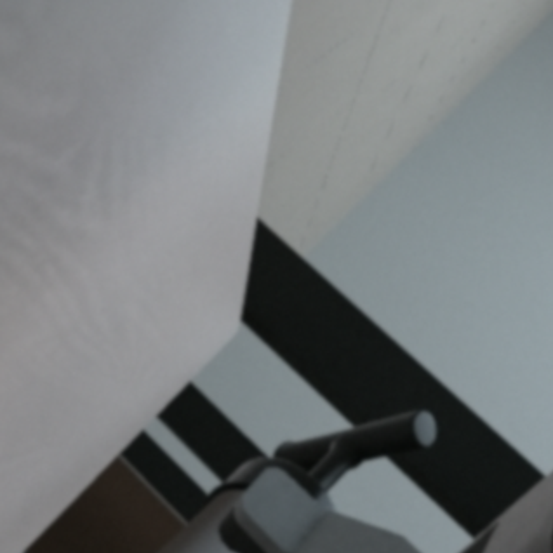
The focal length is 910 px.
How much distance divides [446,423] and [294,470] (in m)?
0.902

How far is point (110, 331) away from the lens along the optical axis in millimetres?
639

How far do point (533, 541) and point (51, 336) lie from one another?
0.413 meters

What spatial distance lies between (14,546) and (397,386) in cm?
47.3

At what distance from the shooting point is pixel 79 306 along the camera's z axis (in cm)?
54.6

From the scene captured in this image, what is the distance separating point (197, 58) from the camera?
1.365ft

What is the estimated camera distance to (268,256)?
1.175m

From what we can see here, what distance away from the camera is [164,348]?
32.36 inches

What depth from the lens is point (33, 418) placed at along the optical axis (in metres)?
0.646

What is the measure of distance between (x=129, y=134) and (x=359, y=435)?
0.645ft

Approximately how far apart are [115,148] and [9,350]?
5.91 inches

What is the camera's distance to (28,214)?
0.398m

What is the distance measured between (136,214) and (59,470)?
1.352ft

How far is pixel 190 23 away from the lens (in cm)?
38.4

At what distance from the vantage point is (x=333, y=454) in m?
0.288

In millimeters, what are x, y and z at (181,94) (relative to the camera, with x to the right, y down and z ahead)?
(-46, -88, 433)

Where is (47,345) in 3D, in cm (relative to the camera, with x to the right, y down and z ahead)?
(-13.7, 4.0, 55.2)

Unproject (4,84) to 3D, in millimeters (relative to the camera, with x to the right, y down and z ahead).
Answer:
(-93, -66, 306)
